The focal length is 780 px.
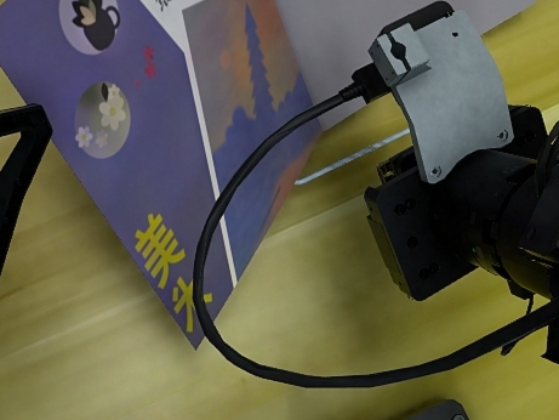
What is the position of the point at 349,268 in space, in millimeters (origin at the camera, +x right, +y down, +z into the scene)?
(49, 41, 541)

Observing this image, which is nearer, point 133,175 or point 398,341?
point 133,175

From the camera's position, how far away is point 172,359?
1.678 ft

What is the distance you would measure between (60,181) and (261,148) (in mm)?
214

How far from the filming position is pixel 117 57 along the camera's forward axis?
367mm

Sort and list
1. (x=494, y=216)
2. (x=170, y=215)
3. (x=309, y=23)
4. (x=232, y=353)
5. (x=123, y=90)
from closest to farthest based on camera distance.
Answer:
(x=232, y=353) → (x=494, y=216) → (x=123, y=90) → (x=170, y=215) → (x=309, y=23)

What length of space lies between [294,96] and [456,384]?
0.740 feet

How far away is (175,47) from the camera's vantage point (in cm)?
40.2

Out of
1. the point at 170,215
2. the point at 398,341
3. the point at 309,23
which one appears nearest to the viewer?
the point at 170,215

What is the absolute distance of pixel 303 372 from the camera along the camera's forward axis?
52.2cm

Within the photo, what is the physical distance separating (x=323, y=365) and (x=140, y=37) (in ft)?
0.850

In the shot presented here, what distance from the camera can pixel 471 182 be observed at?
363mm

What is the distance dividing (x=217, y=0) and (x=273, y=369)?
0.714ft

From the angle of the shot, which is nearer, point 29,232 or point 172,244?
point 172,244

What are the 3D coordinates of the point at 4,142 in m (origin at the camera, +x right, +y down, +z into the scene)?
(-0.187, -0.046, 0.523)

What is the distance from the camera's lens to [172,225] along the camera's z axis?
0.416 m

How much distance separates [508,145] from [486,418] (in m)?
0.224

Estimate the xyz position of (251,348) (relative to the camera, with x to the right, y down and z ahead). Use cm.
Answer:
(-1.9, 9.3, 52.0)

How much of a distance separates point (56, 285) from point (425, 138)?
0.890 ft

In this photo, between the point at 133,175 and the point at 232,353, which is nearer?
the point at 232,353

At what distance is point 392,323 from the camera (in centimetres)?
53.7

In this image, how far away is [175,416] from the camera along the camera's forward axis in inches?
19.87

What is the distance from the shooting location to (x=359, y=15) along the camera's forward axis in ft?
1.689
